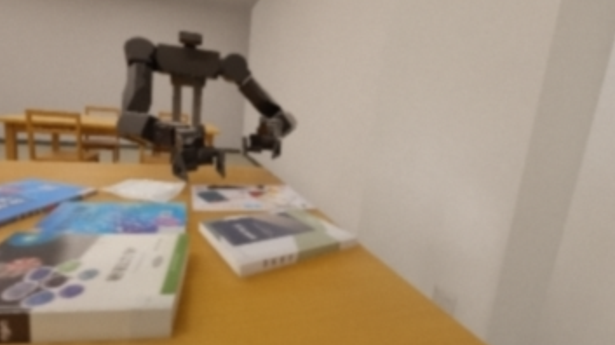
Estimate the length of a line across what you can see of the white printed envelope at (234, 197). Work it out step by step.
Physical span ≈ 32.5 cm
Edges: (191, 197), (302, 197)
Span in pixels = 302 - 191 = 111 px
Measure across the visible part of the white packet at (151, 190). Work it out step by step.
Physical span ≈ 19.8 cm
Edges: (106, 186), (179, 193)
Span in pixels = √((179 - 106)² + (193 - 186)²) = 73 px
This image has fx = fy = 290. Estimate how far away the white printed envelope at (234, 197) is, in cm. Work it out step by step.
Distance = focal length × physical span / span in pixels = 290 × 32.5 / 111 = 84.9 cm
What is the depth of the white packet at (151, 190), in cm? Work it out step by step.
Distance = focal length × physical span / span in pixels = 290 × 19.8 / 73 = 78.7 cm
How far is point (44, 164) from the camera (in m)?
1.017
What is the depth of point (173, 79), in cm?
137.6
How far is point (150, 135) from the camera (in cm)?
100.0
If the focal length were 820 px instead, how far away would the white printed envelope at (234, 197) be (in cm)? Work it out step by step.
Distance = focal length × physical span / span in pixels = 820 × 32.5 / 111 = 240.1 cm
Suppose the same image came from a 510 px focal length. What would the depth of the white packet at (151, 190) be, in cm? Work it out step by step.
Distance = focal length × physical span / span in pixels = 510 × 19.8 / 73 = 138.3 cm
